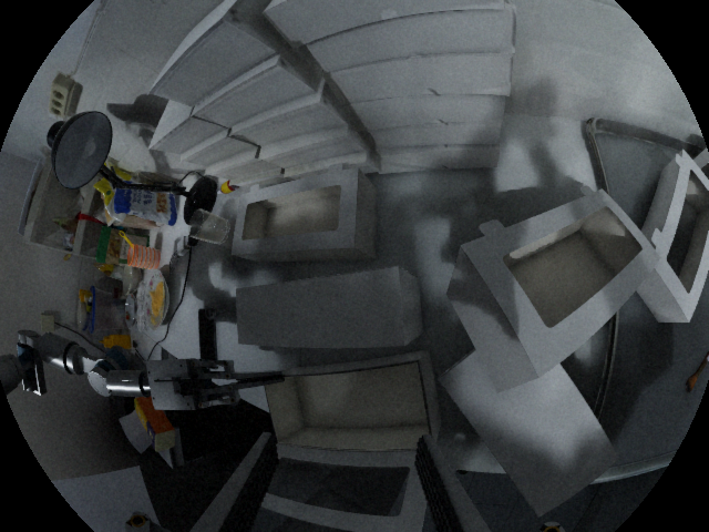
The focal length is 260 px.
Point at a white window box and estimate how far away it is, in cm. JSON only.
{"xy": [309, 229], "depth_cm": 37.7}
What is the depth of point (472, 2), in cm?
11.2
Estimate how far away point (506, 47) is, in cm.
14.7
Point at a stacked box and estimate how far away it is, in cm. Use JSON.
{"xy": [494, 82], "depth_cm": 19.1}
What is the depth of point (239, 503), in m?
0.06
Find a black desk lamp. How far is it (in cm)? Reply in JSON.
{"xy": [84, 157], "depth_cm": 29.4}
